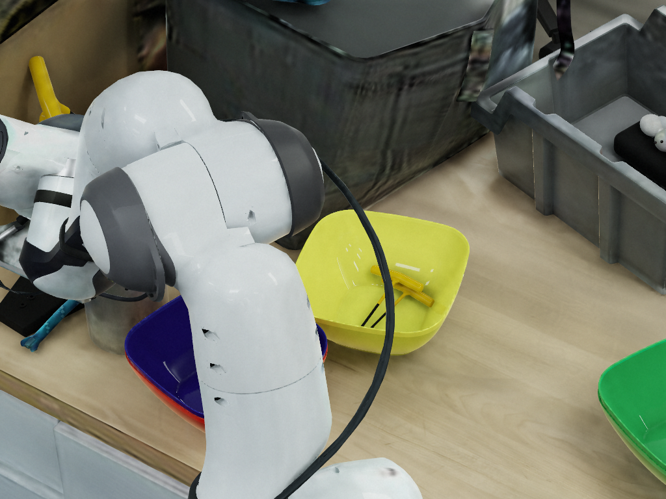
From the hex key near [35, 64], how far is the green bowl near [639, 451] in feet? Just the number.
Answer: 2.8
20ft — is point [493, 123] closer than that to the camera? Return a boolean.
Answer: true
Which is nearer to the camera, would you say: the green bowl near [639, 451] or point [532, 198]?
Answer: green bowl near [639, 451]
Which one is closer up, the blue tube near [34, 340] or point [196, 243]?
Answer: point [196, 243]
Point [588, 453] is less than 21ft from camera, true? Return a boolean.
Answer: true
Find the depth of the hex key near [35, 64]. Use feet. Just the number.
Answer: 9.8
i need the depth for point [110, 446]
Use feet. Just the number.
Answer: 9.7
Point [141, 457] is how far from the camera in feet? Just the number.
Answer: 9.5
